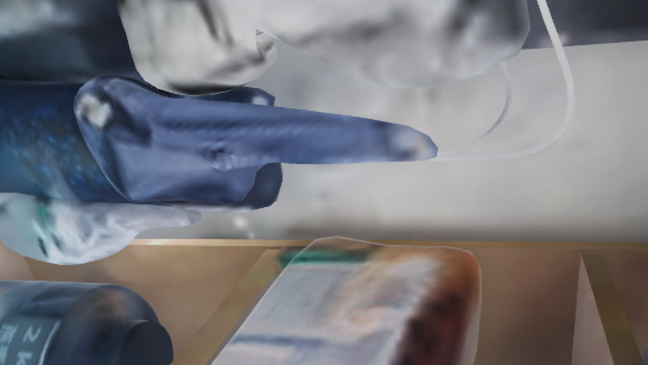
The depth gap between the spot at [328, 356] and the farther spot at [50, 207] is 26.8 cm.
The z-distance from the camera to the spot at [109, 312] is 63.1 cm.
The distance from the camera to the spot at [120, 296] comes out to 65.8 cm.
